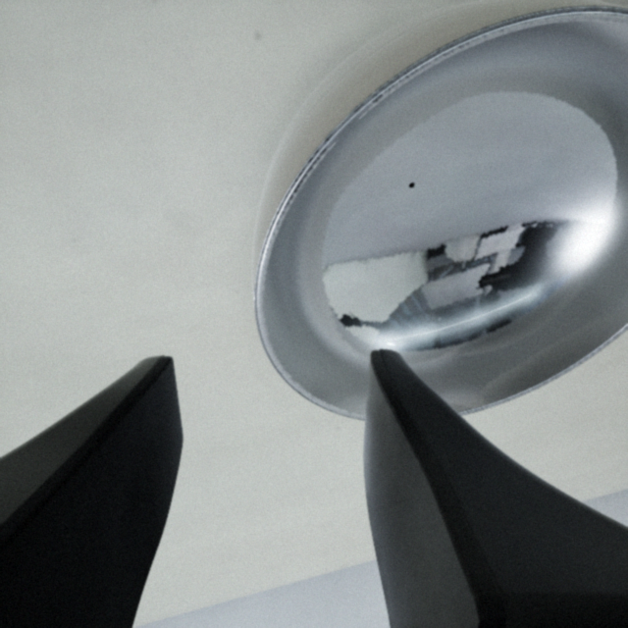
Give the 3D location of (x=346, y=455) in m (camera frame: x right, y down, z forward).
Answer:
(0.021, 0.092, 0.330)

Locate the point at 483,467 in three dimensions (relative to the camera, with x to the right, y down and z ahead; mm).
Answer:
(21, 19, 63)

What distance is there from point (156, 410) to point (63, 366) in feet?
0.510

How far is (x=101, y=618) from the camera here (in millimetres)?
72

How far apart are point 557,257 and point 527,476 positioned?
160mm

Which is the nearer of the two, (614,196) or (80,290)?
(614,196)

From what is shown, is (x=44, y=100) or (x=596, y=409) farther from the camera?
(x=596, y=409)

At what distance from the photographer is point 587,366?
319mm

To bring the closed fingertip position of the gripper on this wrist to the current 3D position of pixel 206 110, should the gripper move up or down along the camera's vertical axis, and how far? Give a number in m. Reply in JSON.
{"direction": "up", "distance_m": 0.082}

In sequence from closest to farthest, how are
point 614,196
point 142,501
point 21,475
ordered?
point 21,475 → point 142,501 → point 614,196

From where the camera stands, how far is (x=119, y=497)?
0.078 metres

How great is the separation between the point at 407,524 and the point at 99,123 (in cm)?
14.9

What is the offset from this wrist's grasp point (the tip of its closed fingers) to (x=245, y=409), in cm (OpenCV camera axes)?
(-2.8, 3.5, 16.1)

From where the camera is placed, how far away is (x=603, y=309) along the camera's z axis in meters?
0.186

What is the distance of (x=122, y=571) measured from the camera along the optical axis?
0.259 feet

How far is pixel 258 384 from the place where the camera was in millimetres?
262

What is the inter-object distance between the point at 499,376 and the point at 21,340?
195mm

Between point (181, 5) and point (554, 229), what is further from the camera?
point (554, 229)

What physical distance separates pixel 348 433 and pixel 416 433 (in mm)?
246

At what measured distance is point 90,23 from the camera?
0.141m

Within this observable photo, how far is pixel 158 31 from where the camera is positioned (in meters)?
0.146

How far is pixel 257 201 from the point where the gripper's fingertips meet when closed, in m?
0.098

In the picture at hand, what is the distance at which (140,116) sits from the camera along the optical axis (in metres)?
0.160

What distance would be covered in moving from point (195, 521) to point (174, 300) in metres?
0.200

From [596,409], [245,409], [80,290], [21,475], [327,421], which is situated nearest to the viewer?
[21,475]

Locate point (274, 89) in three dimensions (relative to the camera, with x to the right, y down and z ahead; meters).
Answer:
(-0.013, -0.072, 0.164)

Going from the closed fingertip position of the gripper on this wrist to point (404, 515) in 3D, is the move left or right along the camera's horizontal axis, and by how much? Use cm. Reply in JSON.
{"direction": "right", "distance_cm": 2.2}
